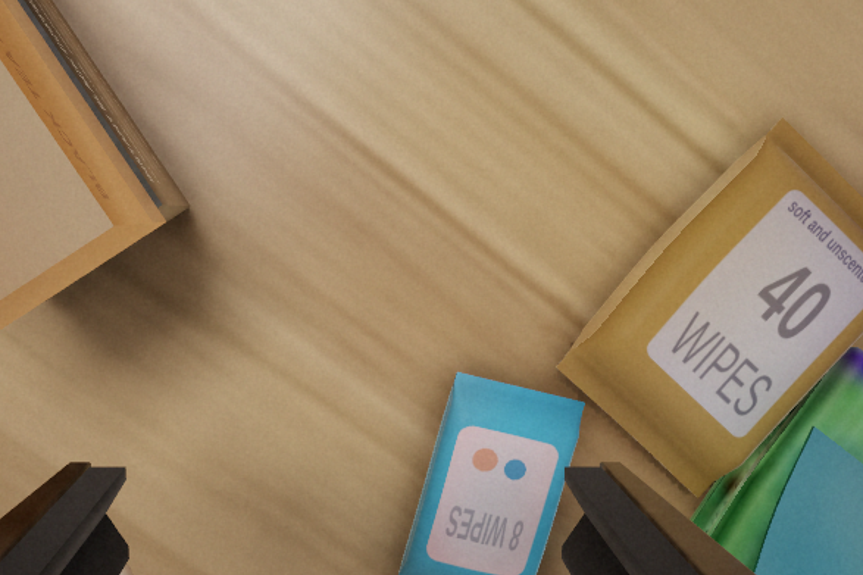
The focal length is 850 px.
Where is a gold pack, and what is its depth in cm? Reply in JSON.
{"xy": [769, 287], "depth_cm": 32.1}
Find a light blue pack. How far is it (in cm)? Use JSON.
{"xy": [491, 472], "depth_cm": 33.3}
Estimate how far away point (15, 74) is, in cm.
18.6
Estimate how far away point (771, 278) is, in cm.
32.1
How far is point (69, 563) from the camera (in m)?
0.155
